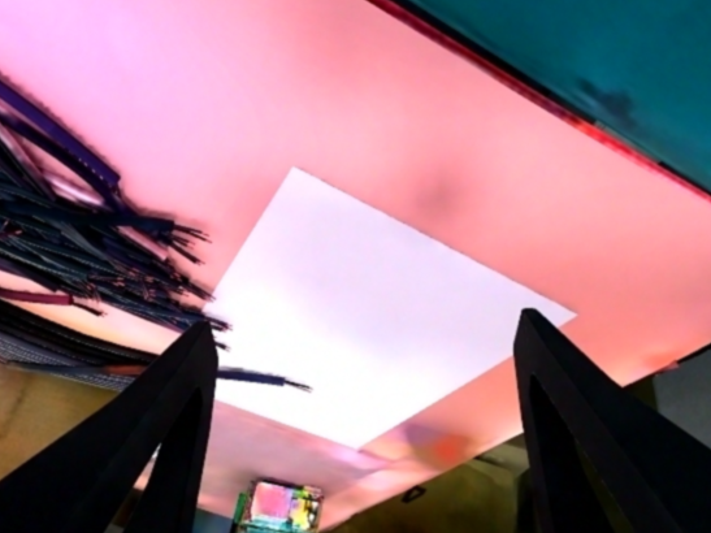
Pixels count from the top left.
How far away from the viewer does the white sheet @ <368, 347> sit? I need it in cm.
Answer: 42.7 cm
Estimate the camera's range to the dark wire @ <59, 135>. I need it in cm.
Answer: 30.7 cm
Could you estimate how far point <53, 390> is from the camera? I need it in cm.
Answer: 49.4 cm
What's the additional depth of the circuit board @ <300, 510> compared with the single loose wire @ <52, 369>? I need it in cm.
Answer: 19.1 cm
What's the distance from my viewpoint to point <95, 316>? I need it in cm.
Answer: 45.6 cm
In the actual world, the single loose wire @ <52, 369> is how far from the white sheet @ <368, 347>? I need it in cm.
Answer: 25.5 cm
